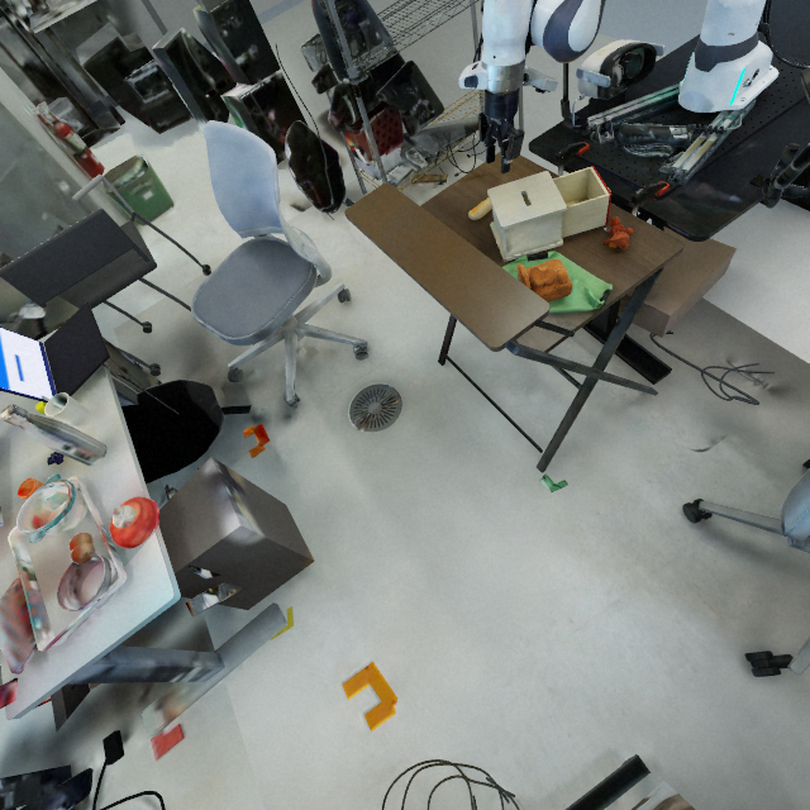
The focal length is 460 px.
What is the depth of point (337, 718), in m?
1.370
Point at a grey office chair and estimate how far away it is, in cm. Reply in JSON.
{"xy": [699, 510], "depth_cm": 135.6}
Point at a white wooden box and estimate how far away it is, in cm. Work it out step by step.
Position in the image: (572, 210)
Edges: (491, 227), (610, 191)
Span in the image = √((610 - 491)² + (227 - 191)²) = 124 px
Physical span ≈ 29.3 cm
Depth = focal length · physical span / span in the image = 460 · 29.3 / 124 = 108.7 cm
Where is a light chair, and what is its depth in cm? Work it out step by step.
Position in the image: (242, 285)
Edges: (193, 294), (306, 234)
Span in the image = √((306 - 193)² + (294 - 234)²) = 128 px
Physical span ≈ 51.7 cm
Depth = focal length · physical span / span in the image = 460 · 51.7 / 128 = 185.8 cm
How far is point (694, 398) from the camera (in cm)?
159.4
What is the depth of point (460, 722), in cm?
129.4
